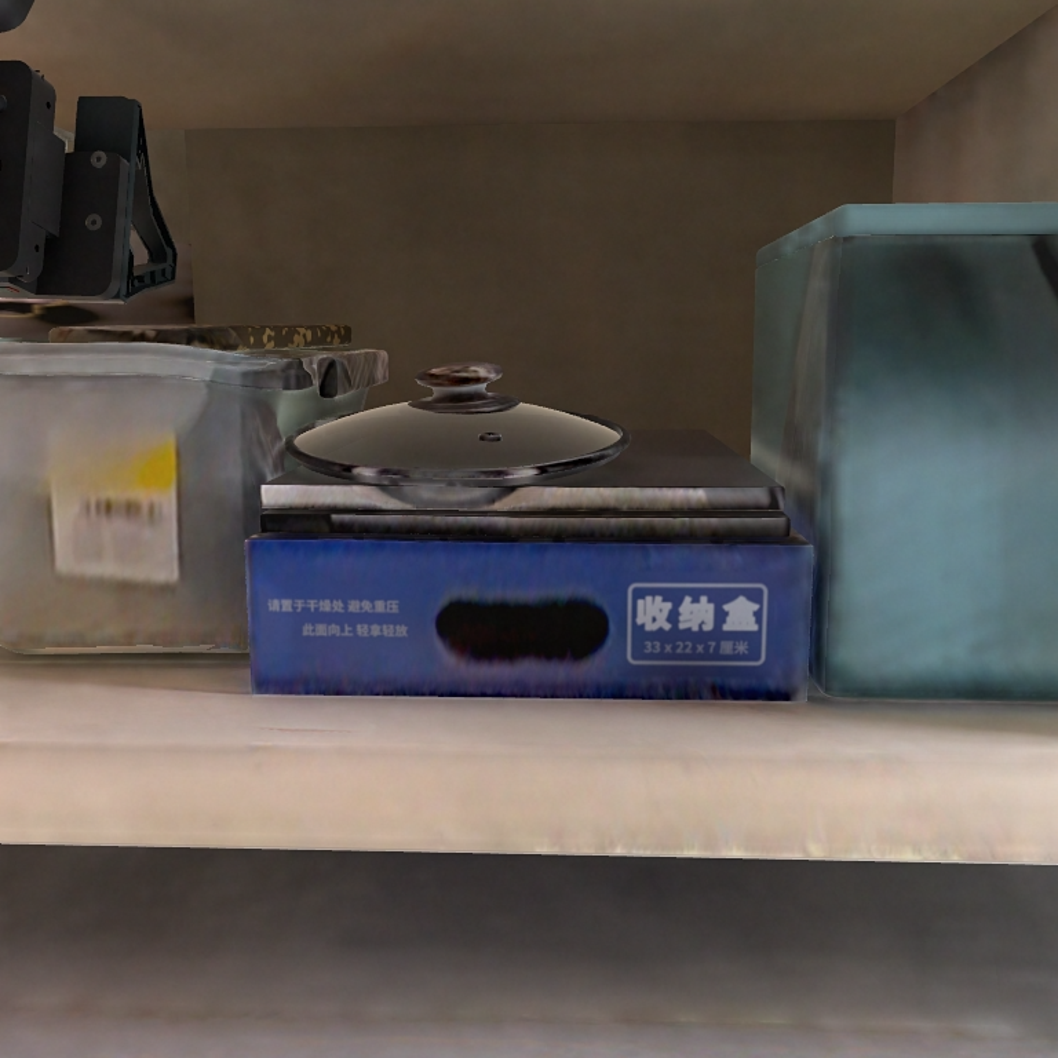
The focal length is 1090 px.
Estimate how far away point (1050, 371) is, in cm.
41.0
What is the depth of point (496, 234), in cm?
79.7
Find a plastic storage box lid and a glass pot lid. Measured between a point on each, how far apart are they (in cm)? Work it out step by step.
Plastic storage box lid: at (329, 365), depth ≈ 49.4 cm
Glass pot lid: at (460, 419), depth ≈ 46.4 cm
Difference across the image ≈ 6.7 cm
Depth difference = 49.4 − 46.4 = 3.0 cm
Total distance = √(difference across the image² + depth difference²) = √(6.7² + 3.0²) = 7.3 cm
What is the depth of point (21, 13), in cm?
35.5
